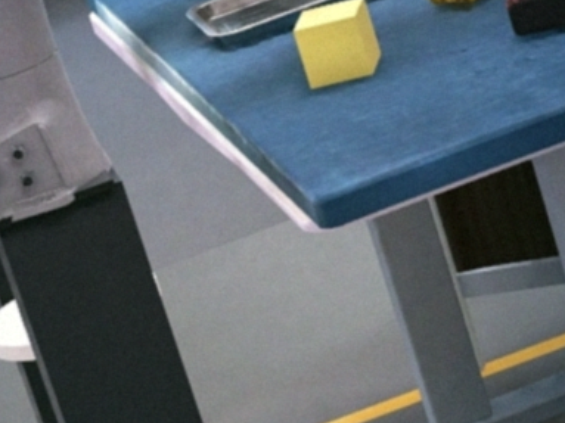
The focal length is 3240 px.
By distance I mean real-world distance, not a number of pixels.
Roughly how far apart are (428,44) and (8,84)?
47.5cm

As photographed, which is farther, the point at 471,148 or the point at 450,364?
the point at 450,364

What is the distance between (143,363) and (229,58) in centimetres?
43.4

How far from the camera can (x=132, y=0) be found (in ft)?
13.46

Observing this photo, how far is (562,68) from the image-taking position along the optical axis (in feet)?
10.82

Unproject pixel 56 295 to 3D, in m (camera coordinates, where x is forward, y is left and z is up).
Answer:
(3.414, 0.238, -0.089)

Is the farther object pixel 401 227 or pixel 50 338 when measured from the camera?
pixel 401 227

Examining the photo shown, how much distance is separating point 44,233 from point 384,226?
96.7cm

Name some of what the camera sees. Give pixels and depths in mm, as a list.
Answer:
- silver tray [238,11]: 3893 mm
- yellow block [329,44]: 3476 mm

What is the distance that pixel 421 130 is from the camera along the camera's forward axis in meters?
3.25

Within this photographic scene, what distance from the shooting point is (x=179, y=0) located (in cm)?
403.1

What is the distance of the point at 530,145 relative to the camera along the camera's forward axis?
3180 mm

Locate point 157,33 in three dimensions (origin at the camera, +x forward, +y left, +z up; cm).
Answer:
(391.5, 15.2, 21.6)

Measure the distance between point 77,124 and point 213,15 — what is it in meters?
0.52

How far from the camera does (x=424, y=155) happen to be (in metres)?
3.17

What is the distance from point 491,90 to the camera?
3.30 meters

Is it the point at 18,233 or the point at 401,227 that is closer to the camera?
the point at 18,233

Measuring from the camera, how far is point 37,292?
3408 millimetres
